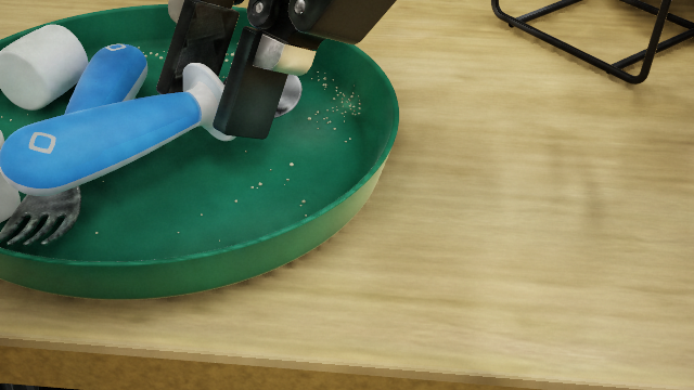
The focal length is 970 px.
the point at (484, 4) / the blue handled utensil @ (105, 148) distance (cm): 25.2
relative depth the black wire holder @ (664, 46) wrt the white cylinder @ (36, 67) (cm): 6.8
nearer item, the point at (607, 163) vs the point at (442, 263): point at (442, 263)
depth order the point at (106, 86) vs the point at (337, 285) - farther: point at (106, 86)
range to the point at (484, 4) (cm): 49.5
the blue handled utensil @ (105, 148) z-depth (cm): 30.9
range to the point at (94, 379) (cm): 30.4
